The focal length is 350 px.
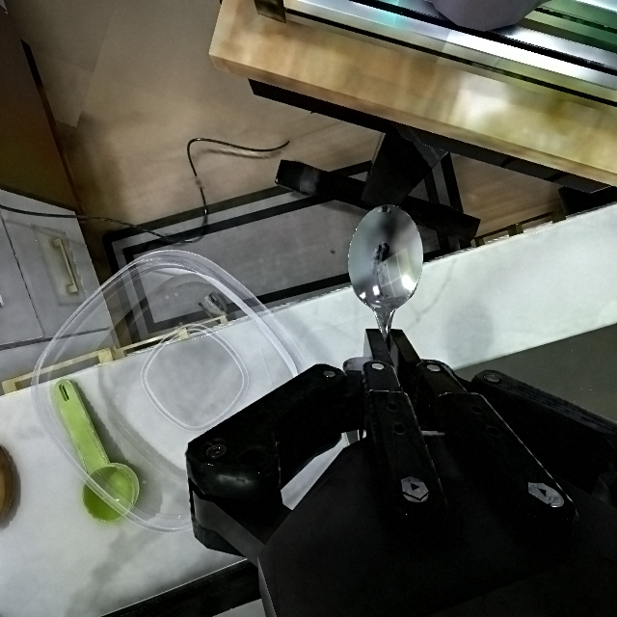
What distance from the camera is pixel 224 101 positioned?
116.4 cm

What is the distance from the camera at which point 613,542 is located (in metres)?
0.066

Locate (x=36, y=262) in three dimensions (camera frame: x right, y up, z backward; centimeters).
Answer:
(-68.1, 11.5, -86.9)

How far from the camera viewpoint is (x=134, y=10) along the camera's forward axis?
116.0 cm

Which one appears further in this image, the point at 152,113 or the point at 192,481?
the point at 152,113

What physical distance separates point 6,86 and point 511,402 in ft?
4.563

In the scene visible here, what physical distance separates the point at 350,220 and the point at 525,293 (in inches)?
37.02

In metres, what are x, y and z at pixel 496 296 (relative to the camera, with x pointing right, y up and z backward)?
(0.141, 0.009, -0.260)

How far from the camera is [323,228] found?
1.162 metres

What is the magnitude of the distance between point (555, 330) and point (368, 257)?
184mm

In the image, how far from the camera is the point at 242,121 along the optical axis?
1.165 meters

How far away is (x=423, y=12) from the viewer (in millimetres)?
393

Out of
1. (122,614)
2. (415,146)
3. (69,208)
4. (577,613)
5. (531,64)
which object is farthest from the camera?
(69,208)

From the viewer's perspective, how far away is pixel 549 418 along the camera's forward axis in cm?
10.2

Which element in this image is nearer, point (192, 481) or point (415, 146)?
point (192, 481)

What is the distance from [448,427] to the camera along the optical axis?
9.9 cm

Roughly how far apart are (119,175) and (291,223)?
24.42 inches
